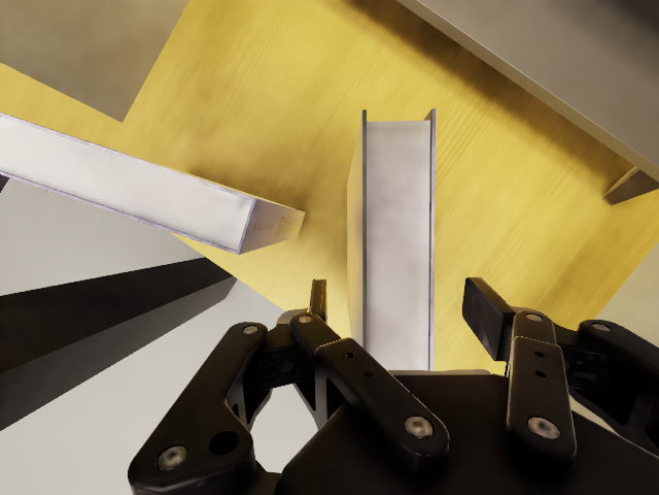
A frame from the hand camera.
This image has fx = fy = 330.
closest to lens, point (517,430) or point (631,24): point (517,430)
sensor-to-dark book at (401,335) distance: 0.171 m
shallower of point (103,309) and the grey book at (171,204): the grey book at (171,204)
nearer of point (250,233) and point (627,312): point (250,233)
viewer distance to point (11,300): 0.434 m
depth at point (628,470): 0.065 m
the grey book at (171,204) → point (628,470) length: 0.207 m
